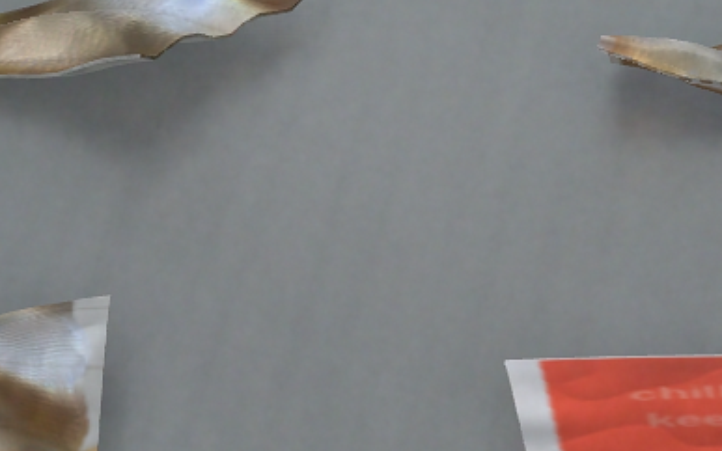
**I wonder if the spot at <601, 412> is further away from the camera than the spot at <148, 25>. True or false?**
false

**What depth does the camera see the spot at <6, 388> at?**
Depth: 0.521 meters.

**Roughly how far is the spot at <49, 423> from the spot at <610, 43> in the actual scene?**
Somewhere around 0.115 meters.

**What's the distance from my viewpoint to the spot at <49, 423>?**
Depth: 0.518 meters.

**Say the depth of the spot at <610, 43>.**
Roughly 0.591 meters.

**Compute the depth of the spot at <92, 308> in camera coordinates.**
Depth: 0.537 meters.

